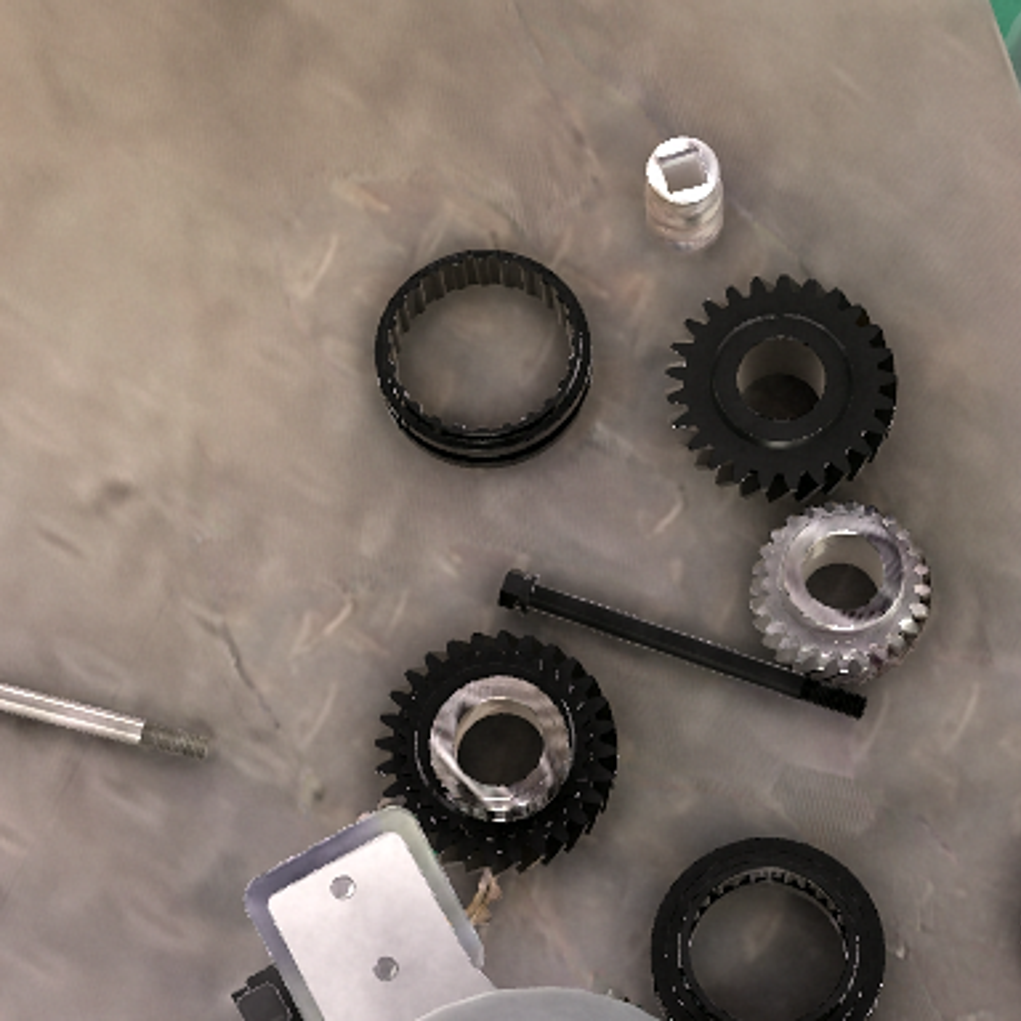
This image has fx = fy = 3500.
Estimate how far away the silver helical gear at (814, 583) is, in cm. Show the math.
Real size ≈ 5.4 cm
Opposite edges: (752, 566), (927, 616)
Size in pixels = √((927 − 752)² + (616 − 566)²) = 182 px
Depth = focal length × real size / size in pixels = 3500 × 5.4 / 182 = 103.8 cm
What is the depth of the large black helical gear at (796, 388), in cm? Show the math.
Real size ≈ 6.9 cm
Opposite edges: (668, 388), (896, 388)
Size in pixels = 896 − 668 = 228 px
Depth = focal length × real size / size in pixels = 3500 × 6.9 / 228 = 105.9 cm
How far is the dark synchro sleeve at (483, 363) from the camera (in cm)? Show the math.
Real size ≈ 6.7 cm
Opposite edges: (483, 249), (483, 467)
Size in pixels = 467 − 249 = 218 px
Depth = focal length × real size / size in pixels = 3500 × 6.7 / 218 = 107.6 cm
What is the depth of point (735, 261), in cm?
109.5
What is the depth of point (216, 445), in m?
1.077
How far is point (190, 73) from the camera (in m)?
1.118
